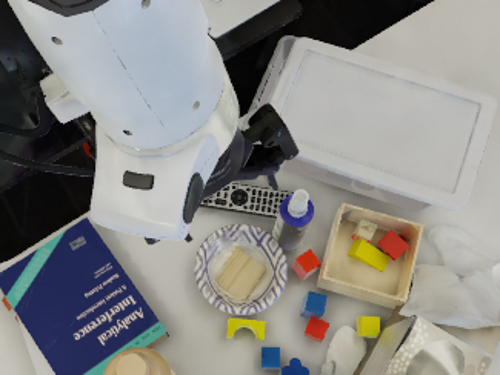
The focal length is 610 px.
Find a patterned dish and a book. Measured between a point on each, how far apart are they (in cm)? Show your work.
Patterned dish: pixel (259, 240), depth ~ 101.2 cm
Book: pixel (97, 315), depth ~ 97.3 cm
Gap across the image ~ 28.8 cm
Depth gap = 101.2 - 97.3 = 3.9 cm
Straight-line distance = sqrt(gap across the image**2 + depth gap**2) = sqrt(28.8**2 + 3.9**2) = 29.1 cm
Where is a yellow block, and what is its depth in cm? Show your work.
Location: (359, 252)
Edge pixels: (351, 245), (387, 263)
Apparent size = sqrt((387 - 351)**2 + (263 - 245)**2) = 40 px
Physical size ~ 6.6 cm
Distance = focal length * physical size / apparent size = 610 * 6.6 / 40 = 100.7 cm
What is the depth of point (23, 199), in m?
1.898
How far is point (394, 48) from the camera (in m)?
1.127
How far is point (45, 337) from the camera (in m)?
0.964
